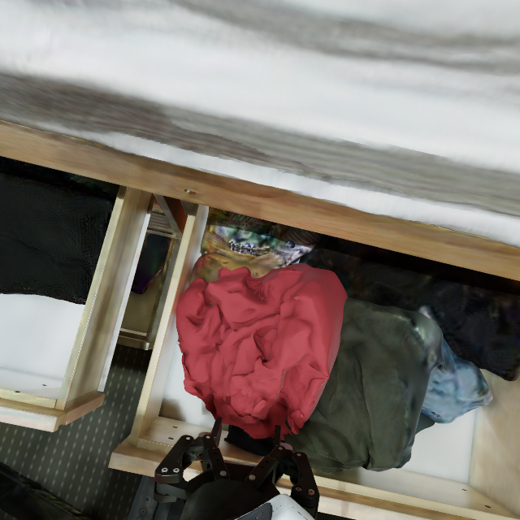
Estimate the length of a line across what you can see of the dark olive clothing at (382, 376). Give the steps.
True size ≈ 27.6 cm
Endpoints: (335, 471), (415, 311)
Size in pixels = sqrt((415 - 335)^2 + (471 - 311)^2) = 179 px
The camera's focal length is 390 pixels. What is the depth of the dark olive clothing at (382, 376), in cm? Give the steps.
Distance from the camera = focal length * true size / size in pixels = 390 * 27.6 / 179 = 60.1 cm
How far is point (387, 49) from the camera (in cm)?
20.7
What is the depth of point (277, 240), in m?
0.652
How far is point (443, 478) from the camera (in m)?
0.694
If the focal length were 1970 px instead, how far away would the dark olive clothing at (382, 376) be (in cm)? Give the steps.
Distance from the camera = focal length * true size / size in pixels = 1970 * 27.6 / 179 = 303.8 cm
